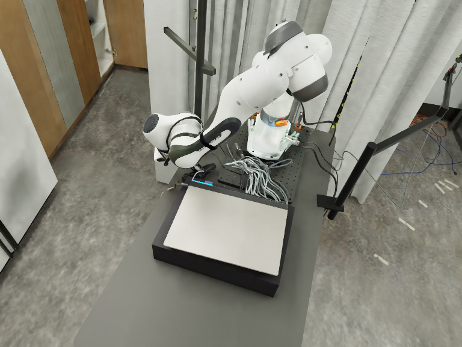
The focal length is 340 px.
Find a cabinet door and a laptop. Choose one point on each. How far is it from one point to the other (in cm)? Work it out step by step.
Cabinet door: at (55, 55), depth ≈ 216.4 cm
Laptop: at (243, 218), depth ≈ 106.7 cm
Gap in the image plane ≈ 147.2 cm
Depth gap = 216.4 − 106.7 = 109.7 cm
Total distance = √(gap in the image plane² + depth gap²) = √(147.2² + 109.7²) = 183.6 cm
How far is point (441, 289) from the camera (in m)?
2.080
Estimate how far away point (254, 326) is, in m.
0.984
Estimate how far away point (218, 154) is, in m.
1.442
